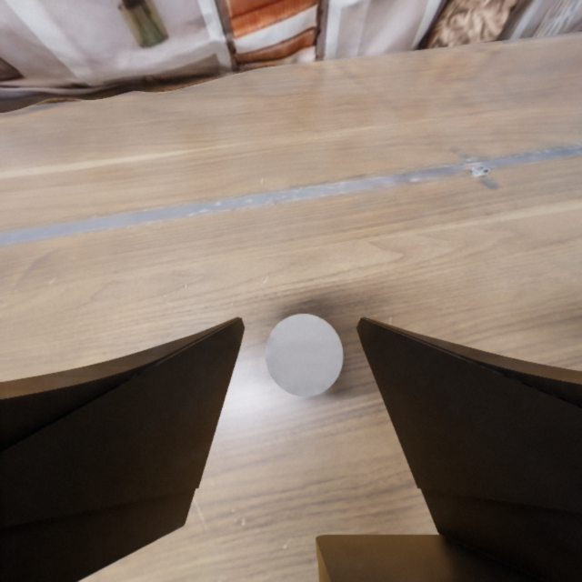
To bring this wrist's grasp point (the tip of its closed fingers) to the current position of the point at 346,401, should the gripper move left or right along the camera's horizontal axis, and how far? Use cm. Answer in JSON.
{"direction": "right", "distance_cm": 4.2}

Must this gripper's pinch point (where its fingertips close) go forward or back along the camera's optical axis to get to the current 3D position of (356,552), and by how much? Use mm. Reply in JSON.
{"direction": "back", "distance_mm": 65}

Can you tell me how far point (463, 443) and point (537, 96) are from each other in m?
0.515

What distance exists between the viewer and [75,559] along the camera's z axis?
0.028 meters

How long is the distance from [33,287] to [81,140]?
21.5 centimetres

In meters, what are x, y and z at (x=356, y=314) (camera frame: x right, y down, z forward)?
(0.065, 0.023, 0.169)

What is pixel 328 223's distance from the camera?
0.651 ft

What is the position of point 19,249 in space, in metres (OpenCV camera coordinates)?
(-0.303, -0.046, 0.190)

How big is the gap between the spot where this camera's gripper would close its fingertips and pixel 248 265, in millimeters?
103

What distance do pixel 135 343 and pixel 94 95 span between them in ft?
1.251

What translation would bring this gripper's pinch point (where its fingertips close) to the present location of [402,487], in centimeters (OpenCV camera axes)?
(8.0, 13.3, 2.4)

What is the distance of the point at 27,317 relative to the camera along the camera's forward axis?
0.170m

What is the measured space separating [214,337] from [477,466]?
8.6cm

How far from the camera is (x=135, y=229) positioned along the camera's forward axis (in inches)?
7.76

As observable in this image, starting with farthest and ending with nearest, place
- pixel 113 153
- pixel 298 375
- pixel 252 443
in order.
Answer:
pixel 113 153
pixel 252 443
pixel 298 375

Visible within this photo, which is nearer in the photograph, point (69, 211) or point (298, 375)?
point (298, 375)

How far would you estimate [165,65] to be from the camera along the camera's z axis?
0.244 m

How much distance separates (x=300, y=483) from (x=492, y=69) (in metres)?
0.619

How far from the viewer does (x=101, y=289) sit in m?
0.177

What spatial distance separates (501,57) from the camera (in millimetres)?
286

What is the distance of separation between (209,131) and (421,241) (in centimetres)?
31.5

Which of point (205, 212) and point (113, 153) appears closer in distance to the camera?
point (205, 212)

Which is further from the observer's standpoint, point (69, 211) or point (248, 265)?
point (69, 211)

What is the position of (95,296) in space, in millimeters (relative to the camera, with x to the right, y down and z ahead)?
(-200, 6, 175)

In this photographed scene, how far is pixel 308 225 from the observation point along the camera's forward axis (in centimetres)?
19.8

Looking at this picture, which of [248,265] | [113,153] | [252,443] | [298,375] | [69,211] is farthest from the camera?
[113,153]

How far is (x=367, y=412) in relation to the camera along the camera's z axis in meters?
0.146
